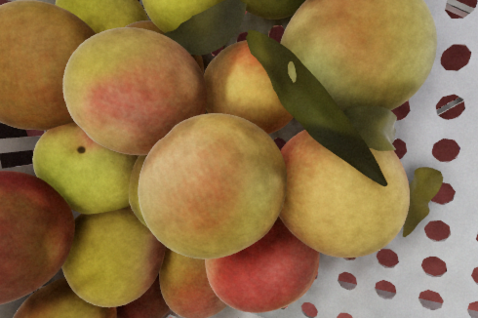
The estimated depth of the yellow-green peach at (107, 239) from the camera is one hundred forty-nine millimetres.
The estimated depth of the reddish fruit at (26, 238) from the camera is one hundred twenty-five millimetres.
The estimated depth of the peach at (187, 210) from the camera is ninety-five millimetres.
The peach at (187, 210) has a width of fifty-three millimetres.
